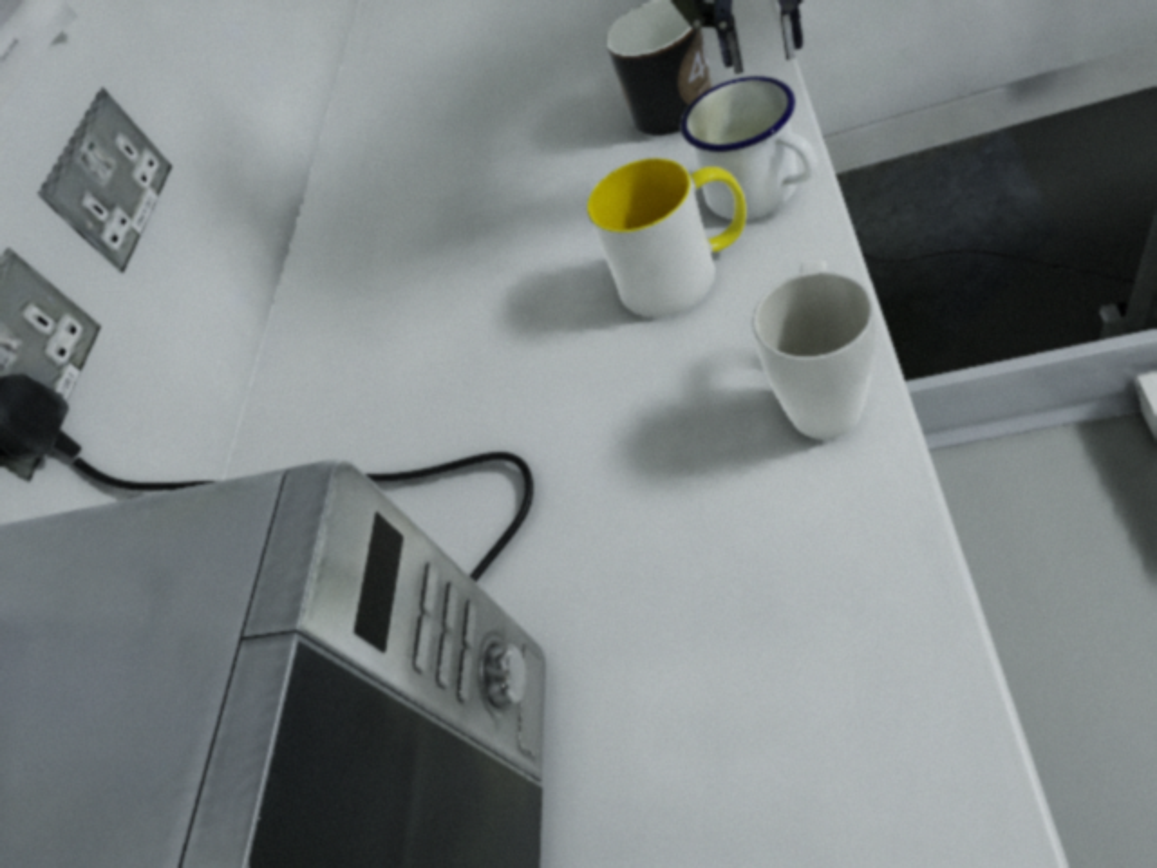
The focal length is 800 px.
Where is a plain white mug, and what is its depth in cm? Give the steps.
Position in the image: (792, 337)
Opposite edges: (813, 260), (813, 437)
Apparent span = 437 - 260 = 177 px
Actual span ≈ 11.6 cm
Distance from the camera = focal length · actual span / apparent span = 800 · 11.6 / 177 = 52.4 cm
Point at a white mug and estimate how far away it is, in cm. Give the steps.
Position in the image: (752, 154)
Opposite edges: (723, 83), (780, 205)
Apparent span = √((780 - 723)² + (205 - 83)²) = 135 px
Actual span ≈ 11.3 cm
Distance from the camera = focal length · actual span / apparent span = 800 · 11.3 / 135 = 67.0 cm
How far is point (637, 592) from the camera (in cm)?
53.2
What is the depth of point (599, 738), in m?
0.486
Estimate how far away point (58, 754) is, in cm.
28.4
